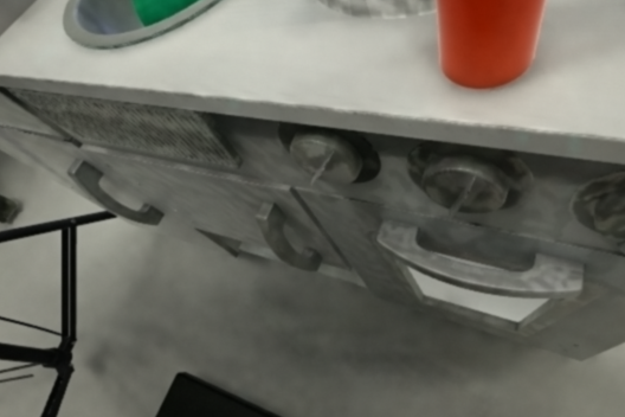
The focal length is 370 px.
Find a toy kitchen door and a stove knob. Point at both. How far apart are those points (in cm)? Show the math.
Toy kitchen door: at (73, 174), depth ≈ 38.1 cm
Stove knob: at (463, 183), depth ≈ 16.5 cm
Difference across the image ≈ 34.2 cm
Depth difference = 38.1 - 16.5 = 21.6 cm
Distance = sqrt(difference across the image^2 + depth difference^2) = sqrt(34.2^2 + 21.6^2) = 40.4 cm
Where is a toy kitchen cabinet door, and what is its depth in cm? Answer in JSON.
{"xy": [217, 199], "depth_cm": 34.3}
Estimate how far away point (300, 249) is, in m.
0.402
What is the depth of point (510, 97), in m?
0.136
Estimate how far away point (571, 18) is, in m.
0.146
